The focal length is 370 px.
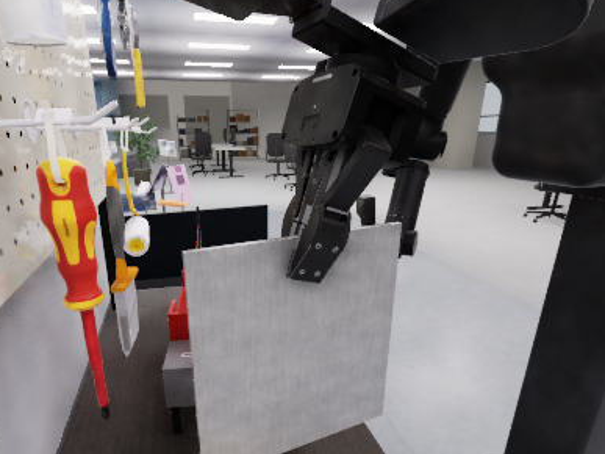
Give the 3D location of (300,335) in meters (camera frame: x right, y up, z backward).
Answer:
(-0.005, -0.087, -0.281)

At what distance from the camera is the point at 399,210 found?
95.2cm

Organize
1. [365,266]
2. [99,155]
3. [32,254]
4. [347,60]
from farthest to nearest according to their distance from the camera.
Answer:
[99,155] → [32,254] → [365,266] → [347,60]

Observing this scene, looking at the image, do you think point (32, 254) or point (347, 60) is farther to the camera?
point (32, 254)

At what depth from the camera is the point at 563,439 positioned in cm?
78.8

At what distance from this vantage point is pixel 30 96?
1.170ft

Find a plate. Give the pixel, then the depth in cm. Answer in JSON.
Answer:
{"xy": [249, 399], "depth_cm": 27.0}

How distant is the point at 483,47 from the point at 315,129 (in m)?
0.10

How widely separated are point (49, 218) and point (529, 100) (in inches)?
25.96

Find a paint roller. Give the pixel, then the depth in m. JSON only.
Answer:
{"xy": [135, 229], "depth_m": 0.549}

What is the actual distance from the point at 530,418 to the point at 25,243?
1.01 meters

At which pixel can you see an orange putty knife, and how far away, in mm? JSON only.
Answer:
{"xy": [125, 307], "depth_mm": 401}

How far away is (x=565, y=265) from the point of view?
78.5cm

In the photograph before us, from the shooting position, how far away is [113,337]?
0.68 m

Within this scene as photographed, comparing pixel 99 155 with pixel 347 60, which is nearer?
pixel 347 60

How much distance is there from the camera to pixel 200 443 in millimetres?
256

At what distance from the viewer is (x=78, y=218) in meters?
0.22

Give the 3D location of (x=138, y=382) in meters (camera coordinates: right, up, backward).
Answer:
(-0.271, -0.256, -0.554)

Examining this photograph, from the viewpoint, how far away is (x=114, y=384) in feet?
1.79

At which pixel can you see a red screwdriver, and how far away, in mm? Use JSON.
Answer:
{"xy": [60, 201], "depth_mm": 213}

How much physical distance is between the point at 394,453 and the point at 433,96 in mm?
1343
